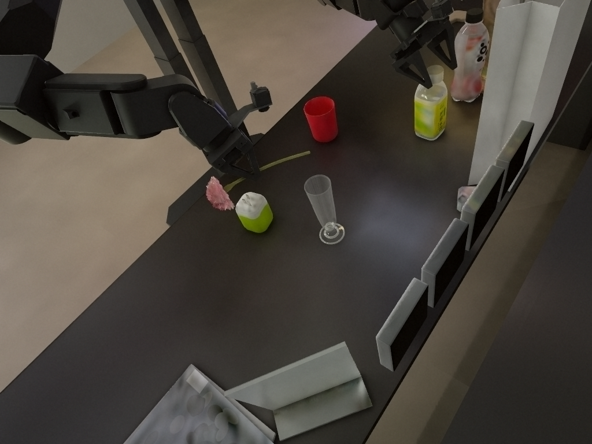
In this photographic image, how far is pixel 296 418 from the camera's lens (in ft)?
2.00

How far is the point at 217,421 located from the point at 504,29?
714 mm

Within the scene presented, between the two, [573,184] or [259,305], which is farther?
[573,184]

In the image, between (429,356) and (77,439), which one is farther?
(429,356)

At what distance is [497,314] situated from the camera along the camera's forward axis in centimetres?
136.7

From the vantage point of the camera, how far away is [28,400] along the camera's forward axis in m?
0.75

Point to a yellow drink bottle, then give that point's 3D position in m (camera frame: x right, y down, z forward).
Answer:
(436, 97), at (0.285, -0.253, 0.809)

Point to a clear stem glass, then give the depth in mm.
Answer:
(322,189), 736 mm

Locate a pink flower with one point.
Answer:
(215, 198)

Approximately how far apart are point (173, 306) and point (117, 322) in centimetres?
12.2

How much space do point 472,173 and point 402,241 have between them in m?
0.19

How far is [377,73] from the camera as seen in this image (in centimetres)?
110.3

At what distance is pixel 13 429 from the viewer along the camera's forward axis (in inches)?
28.41

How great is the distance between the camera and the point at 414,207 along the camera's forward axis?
80.1 cm

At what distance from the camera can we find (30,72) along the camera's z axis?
53.6cm

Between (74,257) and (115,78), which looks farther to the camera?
(74,257)

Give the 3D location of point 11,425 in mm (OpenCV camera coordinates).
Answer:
(-519, 371, 728)

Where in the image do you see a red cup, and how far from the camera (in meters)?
(324, 111), 0.979 meters

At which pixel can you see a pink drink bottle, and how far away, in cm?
(465, 84), 90.7 cm

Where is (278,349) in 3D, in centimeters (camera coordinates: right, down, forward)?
(-3.1, 22.1, 69.1)

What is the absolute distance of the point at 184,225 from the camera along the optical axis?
3.048 feet

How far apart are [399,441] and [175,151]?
1.91 metres
